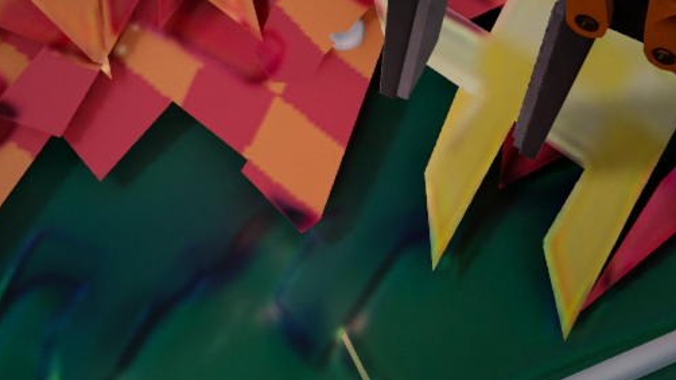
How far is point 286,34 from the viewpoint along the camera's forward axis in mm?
733

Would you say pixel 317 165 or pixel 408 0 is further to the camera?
pixel 317 165

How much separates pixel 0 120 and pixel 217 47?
0.06 m

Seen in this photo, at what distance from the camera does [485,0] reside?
0.73m

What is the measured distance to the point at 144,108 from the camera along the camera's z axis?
2.395 feet

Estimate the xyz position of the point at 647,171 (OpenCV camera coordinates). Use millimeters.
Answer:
(84, -5, 711)

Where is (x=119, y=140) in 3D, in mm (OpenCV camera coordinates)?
(-60, -14, 726)

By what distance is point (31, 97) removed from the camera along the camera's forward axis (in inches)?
28.66

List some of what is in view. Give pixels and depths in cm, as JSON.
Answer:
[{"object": "paper craft", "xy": [74, 6], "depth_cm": 73.8}]

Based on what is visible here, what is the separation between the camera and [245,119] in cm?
72.5

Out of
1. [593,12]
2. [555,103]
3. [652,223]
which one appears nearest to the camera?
[593,12]

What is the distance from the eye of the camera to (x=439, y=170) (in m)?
0.71

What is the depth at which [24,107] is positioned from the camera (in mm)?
727

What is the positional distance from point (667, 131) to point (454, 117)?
58mm

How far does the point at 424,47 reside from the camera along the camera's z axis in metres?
0.65

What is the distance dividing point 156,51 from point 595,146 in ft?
0.41

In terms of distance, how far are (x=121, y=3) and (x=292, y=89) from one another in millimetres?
56

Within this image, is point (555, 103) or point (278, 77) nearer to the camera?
point (555, 103)
